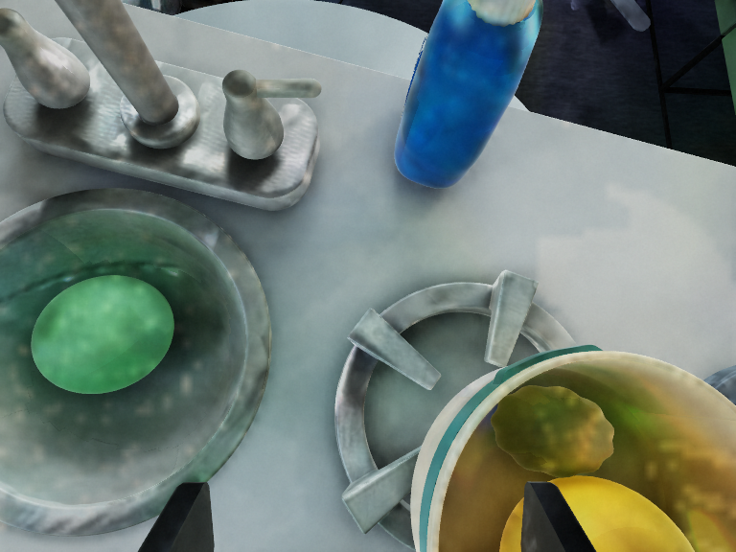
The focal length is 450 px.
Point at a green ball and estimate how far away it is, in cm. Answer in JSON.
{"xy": [108, 340], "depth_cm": 22.5}
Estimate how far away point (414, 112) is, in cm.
19.6
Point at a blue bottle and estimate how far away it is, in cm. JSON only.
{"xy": [482, 64], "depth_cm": 16.3}
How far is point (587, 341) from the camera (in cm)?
24.2
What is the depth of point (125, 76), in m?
0.186
